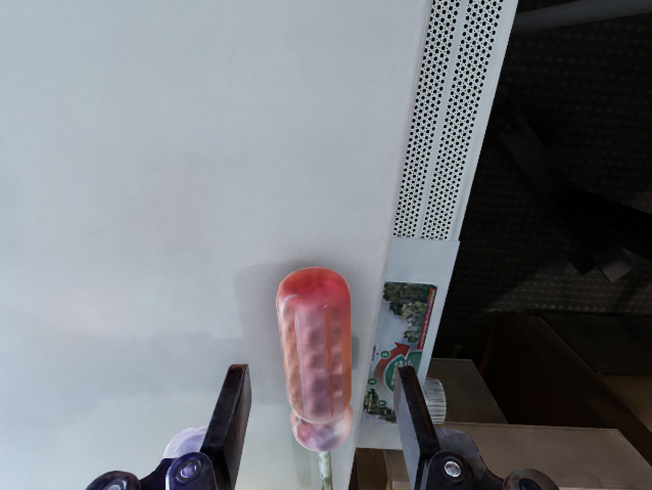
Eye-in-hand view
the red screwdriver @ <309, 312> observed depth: 4.5 in
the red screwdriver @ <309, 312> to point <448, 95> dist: 9.3 in
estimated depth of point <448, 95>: 10.7 in
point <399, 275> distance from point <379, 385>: 5.8 in
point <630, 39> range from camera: 30.9 in
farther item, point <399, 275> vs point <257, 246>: point <399, 275>
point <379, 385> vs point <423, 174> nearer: point <423, 174>
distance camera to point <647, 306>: 42.4 in
